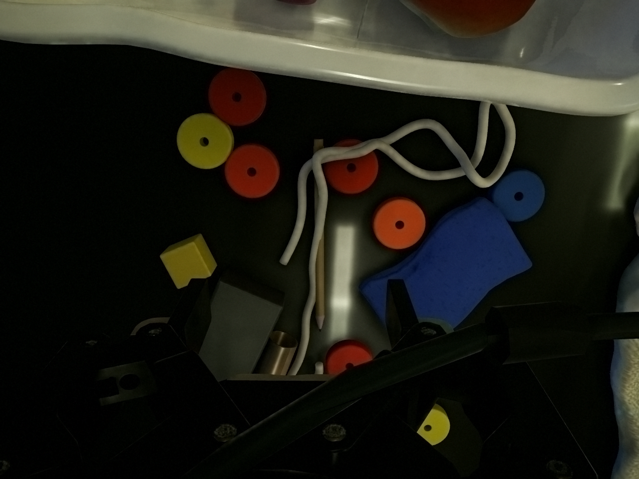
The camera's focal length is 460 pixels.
Where does the yellow disc at (193, 152) sit relative to the end effector, in its frame, along all three axes?
Answer: Estimate: 7.5 cm left, 3.5 cm up and 12.7 cm forward.
From the wrist camera, does the yellow cube show up left or right of the gripper?
Answer: Left, no doubt.
Along the tool's pointing axis, how far past the tip is the orange disc at (403, 237)?
Answer: Still 12.2 cm.
how far to point (454, 84) from the fingertips
Answer: 11.9 cm, roughly.
You're looking through the wrist camera. How would you move to aim straight at the red disc at (228, 110)?
Answer: You'd go 5.0 cm left and 6.2 cm up.
fingertips to the yellow cube, forward component along the gripper's axis only?
Answer: 10.9 cm.
How far must the fingertips go to be at point (339, 132)?
Answer: Distance is 14.8 cm.
